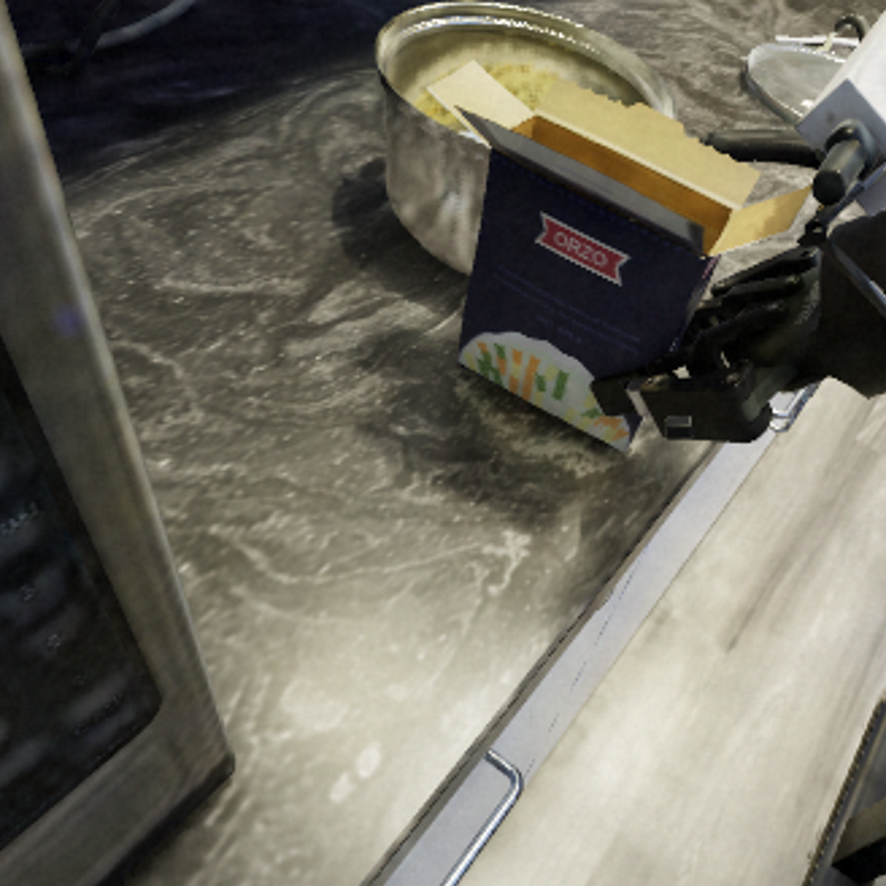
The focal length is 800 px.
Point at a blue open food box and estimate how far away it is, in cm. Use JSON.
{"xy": [603, 228], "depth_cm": 34.3}
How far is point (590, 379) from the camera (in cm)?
40.6
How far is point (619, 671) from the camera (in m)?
1.349
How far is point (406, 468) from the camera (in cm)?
40.2
